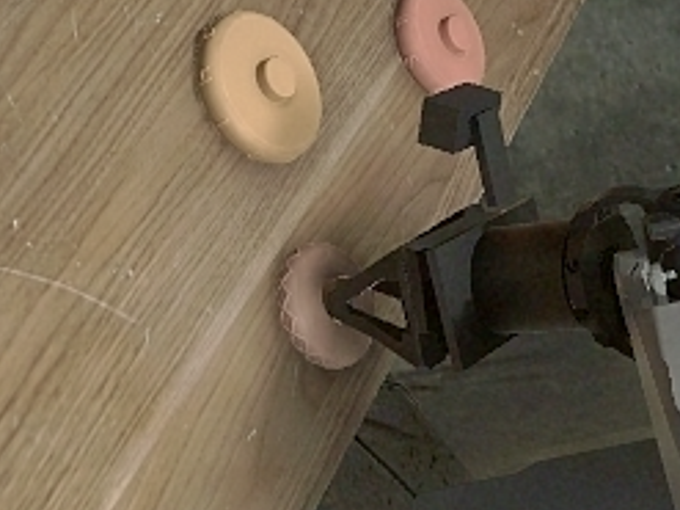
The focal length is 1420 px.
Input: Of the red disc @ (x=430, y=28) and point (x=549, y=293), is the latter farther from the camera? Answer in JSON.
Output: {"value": false}
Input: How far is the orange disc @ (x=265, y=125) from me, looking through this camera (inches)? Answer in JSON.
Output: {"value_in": 32.7}
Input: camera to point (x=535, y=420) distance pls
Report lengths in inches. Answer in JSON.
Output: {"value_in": 85.9}
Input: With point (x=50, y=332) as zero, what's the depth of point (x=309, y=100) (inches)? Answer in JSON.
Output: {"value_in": 6.6}
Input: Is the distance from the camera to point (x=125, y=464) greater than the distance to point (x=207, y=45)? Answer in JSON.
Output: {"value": false}
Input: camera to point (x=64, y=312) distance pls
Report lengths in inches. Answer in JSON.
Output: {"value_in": 27.9}
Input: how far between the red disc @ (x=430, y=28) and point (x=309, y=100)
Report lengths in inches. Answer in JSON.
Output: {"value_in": 5.9}
